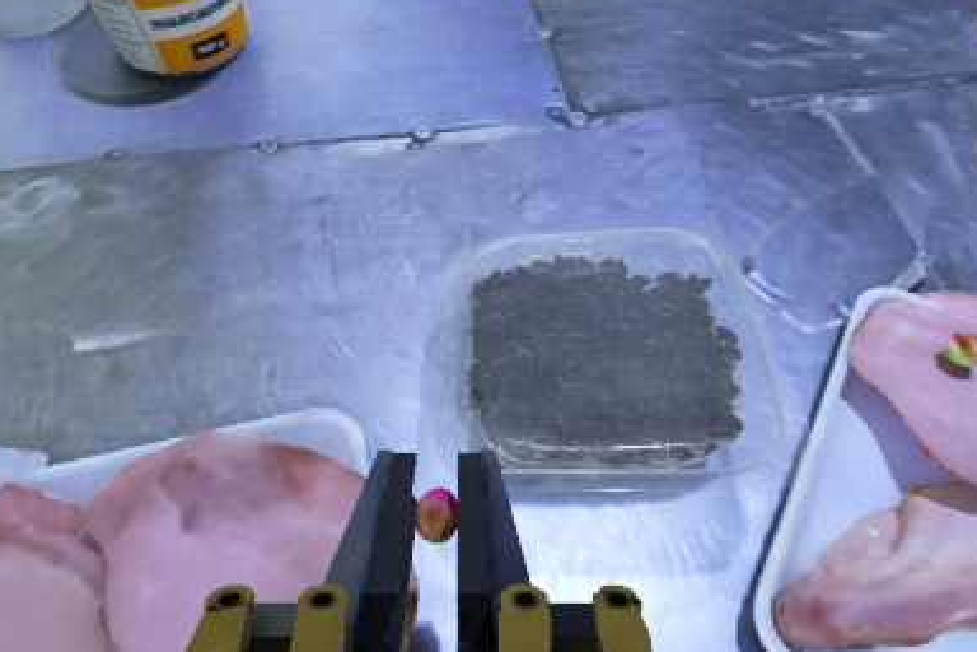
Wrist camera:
To aim directly at the clear plastic container seen at (x=522, y=334), the end effector must shift, in its own camera frame, up.
Measured at the fingertips, my distance to the ham slice seen at (x=955, y=418) is 256 mm.
Relative to the jaws, the side-to-side position of the clear plastic container seen at (x=522, y=334) is 34 mm right.
